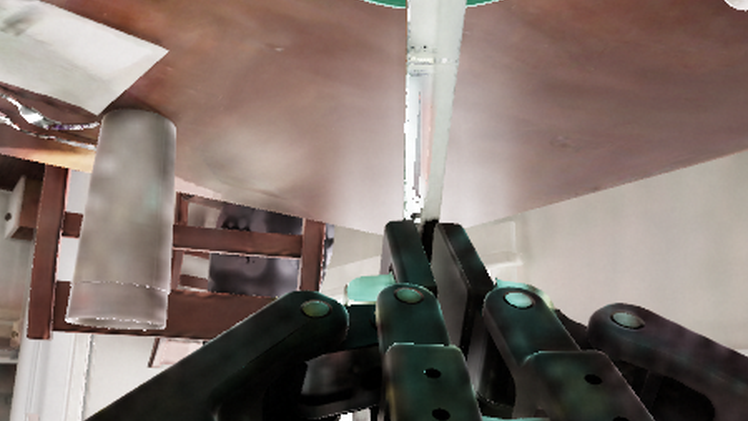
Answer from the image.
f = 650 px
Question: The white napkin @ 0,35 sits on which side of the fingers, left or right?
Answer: left

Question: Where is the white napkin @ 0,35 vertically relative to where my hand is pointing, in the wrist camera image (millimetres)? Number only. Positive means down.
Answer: -5

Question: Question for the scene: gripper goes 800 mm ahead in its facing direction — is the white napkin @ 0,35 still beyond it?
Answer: No.

